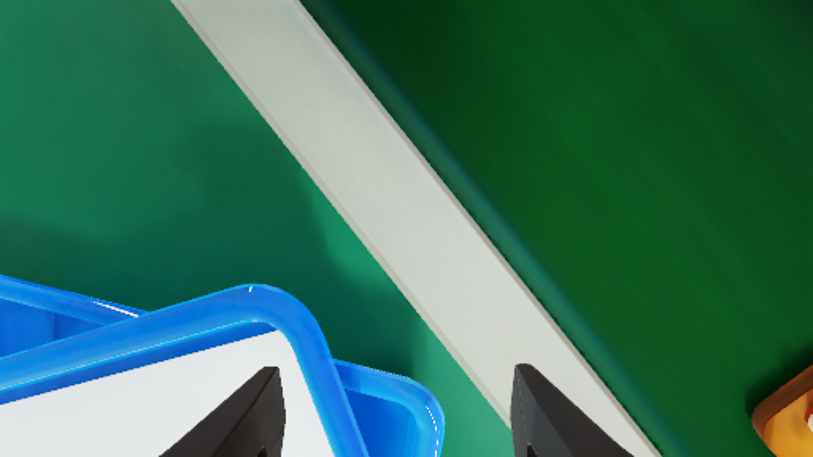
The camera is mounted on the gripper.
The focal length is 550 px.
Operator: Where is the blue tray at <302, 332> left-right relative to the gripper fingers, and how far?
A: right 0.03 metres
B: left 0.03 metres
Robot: B
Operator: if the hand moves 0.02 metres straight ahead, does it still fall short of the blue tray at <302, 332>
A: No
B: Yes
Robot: B
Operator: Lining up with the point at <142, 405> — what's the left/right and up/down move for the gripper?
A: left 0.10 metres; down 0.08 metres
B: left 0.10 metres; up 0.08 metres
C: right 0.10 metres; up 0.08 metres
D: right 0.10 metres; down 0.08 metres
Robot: A
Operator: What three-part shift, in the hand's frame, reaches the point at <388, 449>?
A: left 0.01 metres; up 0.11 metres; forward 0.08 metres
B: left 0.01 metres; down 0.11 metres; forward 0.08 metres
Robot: B
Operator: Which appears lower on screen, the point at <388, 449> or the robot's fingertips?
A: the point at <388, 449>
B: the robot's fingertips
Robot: A
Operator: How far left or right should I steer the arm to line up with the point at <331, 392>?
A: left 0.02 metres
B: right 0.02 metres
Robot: A
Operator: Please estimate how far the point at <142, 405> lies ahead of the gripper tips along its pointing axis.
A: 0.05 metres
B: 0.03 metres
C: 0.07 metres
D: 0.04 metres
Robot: C
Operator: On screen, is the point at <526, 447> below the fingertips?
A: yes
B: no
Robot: A
